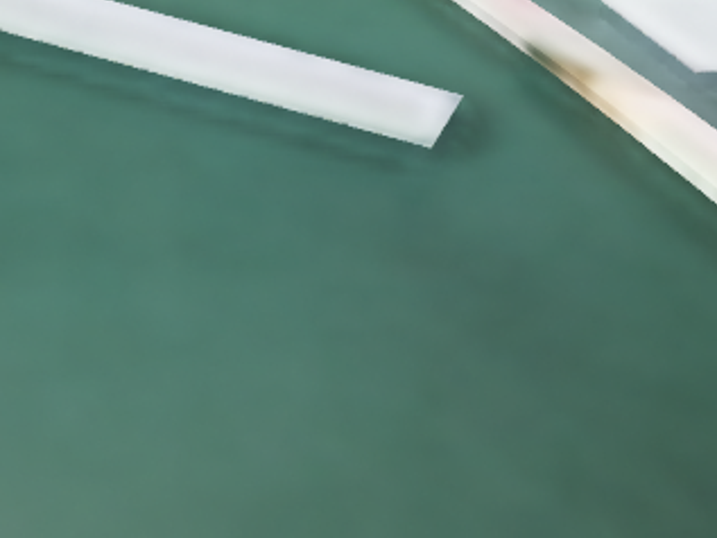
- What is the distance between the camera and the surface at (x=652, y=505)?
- 4.0 inches
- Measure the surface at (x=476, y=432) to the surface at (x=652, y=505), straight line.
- 0.6 inches
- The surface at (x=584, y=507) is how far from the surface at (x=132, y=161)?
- 2.3 inches
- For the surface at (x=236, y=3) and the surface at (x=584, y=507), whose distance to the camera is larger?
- the surface at (x=236, y=3)
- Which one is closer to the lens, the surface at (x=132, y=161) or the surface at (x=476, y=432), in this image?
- the surface at (x=476, y=432)
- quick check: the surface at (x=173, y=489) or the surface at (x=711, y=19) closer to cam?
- the surface at (x=173, y=489)
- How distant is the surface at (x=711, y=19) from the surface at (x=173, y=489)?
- 4.6 inches
